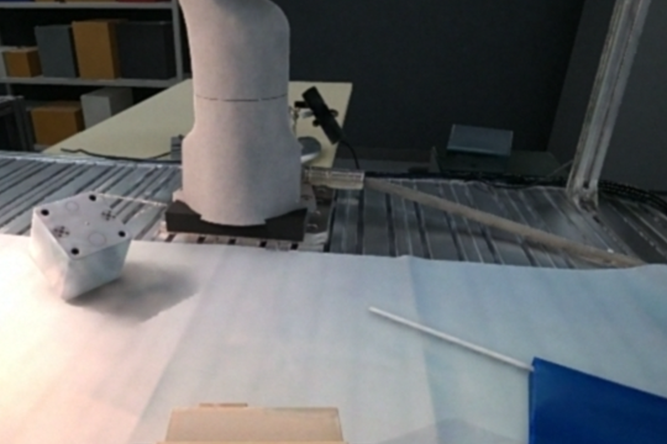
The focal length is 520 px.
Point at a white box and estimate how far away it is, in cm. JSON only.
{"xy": [83, 249], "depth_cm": 50.2}
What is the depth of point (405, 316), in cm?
51.3
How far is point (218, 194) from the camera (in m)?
0.613
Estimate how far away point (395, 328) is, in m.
0.495
